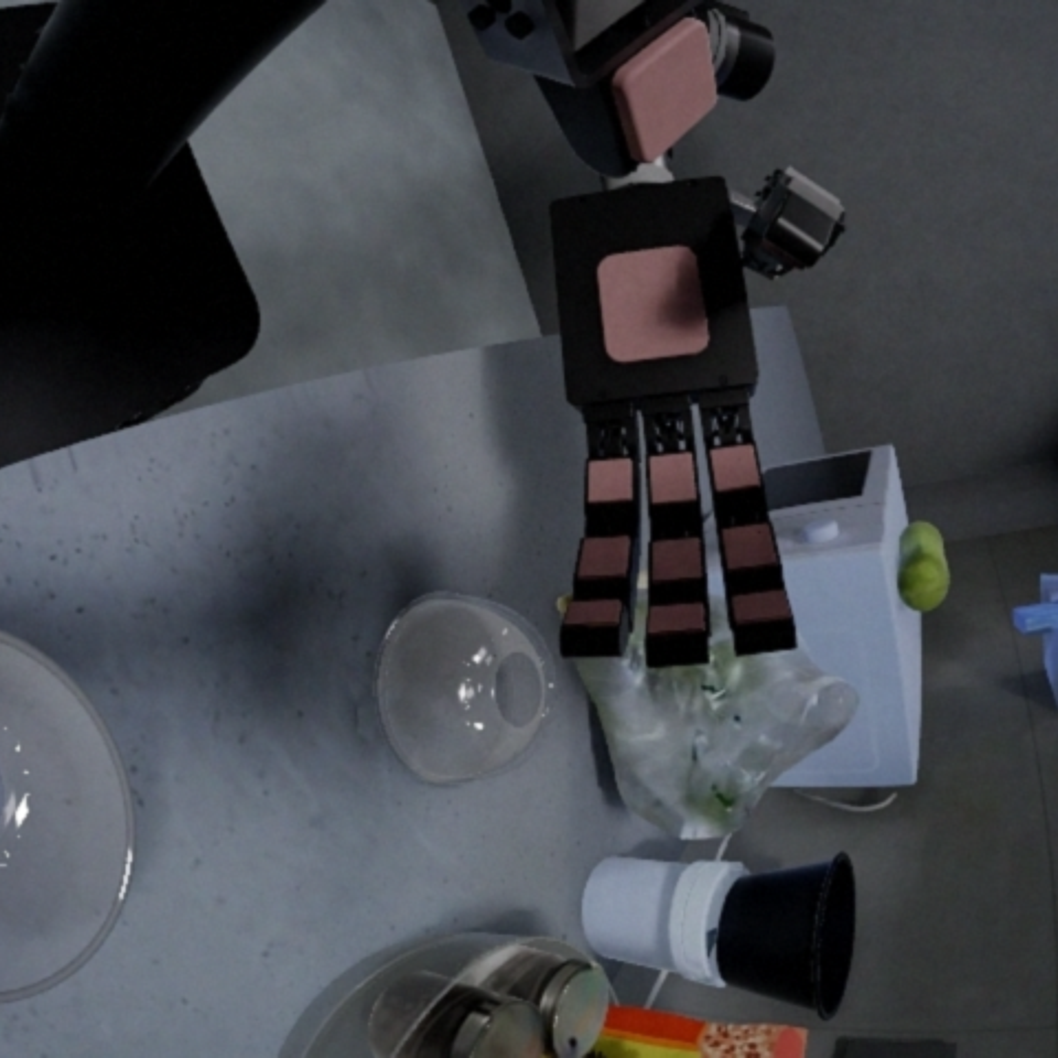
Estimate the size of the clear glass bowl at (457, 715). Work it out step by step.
Actual span ~ 12.3 cm
Edges: (445, 590), (483, 779)
Span in pixels = sqrt((483 - 445)**2 + (779 - 590)**2) = 193 px
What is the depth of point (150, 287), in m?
0.63
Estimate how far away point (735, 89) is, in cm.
41.8
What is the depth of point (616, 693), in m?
0.53
